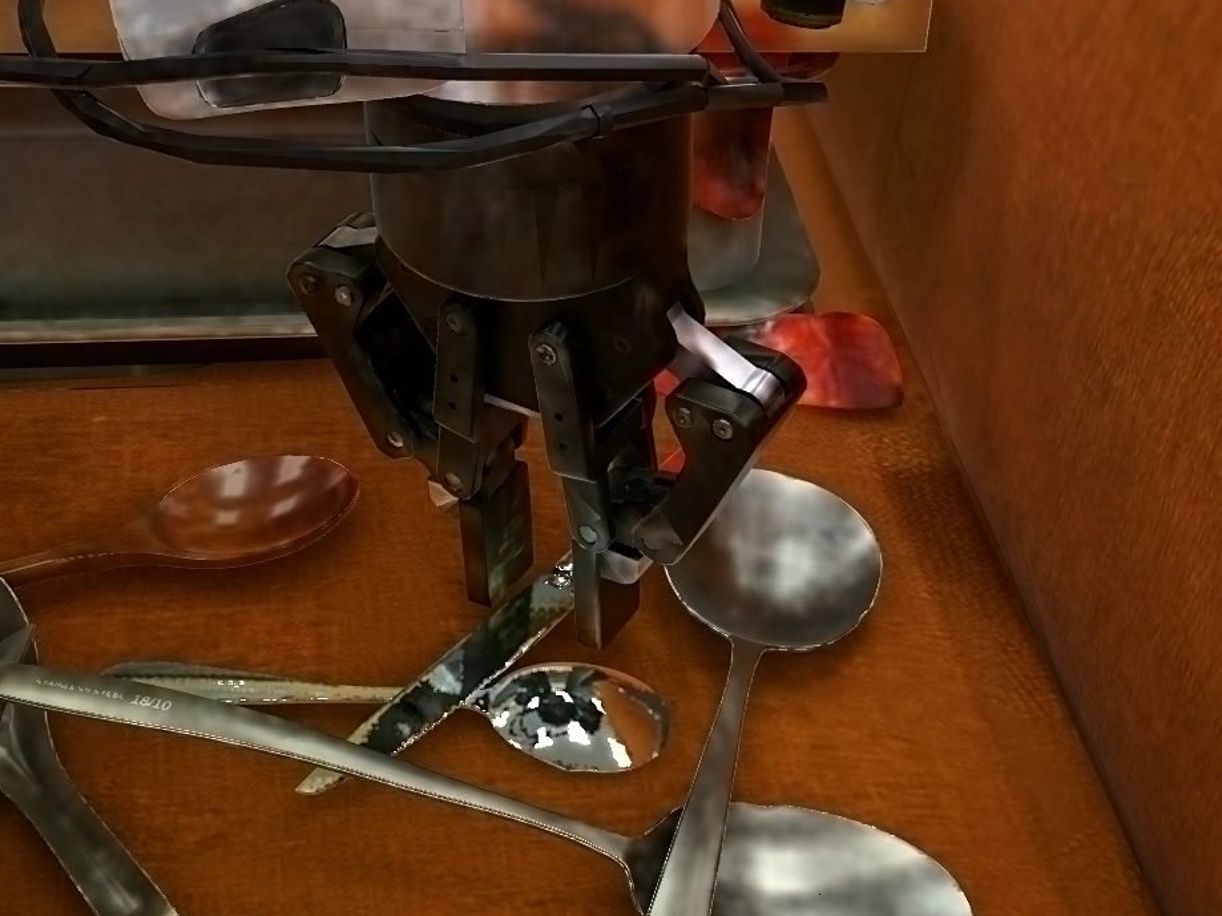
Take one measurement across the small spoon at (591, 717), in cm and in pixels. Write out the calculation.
Actual size: about 4.9 cm
Edge pixels: (480, 713), (669, 721)
Size in pixels = sqrt((669 - 480)^2 + (721 - 713)^2) = 189 px
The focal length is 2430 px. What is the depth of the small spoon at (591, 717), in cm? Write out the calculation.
Distance = focal length * actual size / size in pixels = 2430 * 4.9 / 189 = 63.0 cm
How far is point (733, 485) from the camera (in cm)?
58.1
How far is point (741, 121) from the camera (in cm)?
72.2
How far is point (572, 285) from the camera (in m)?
0.542
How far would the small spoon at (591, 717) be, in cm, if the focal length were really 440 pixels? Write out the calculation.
Distance = focal length * actual size / size in pixels = 440 * 4.9 / 189 = 11.4 cm
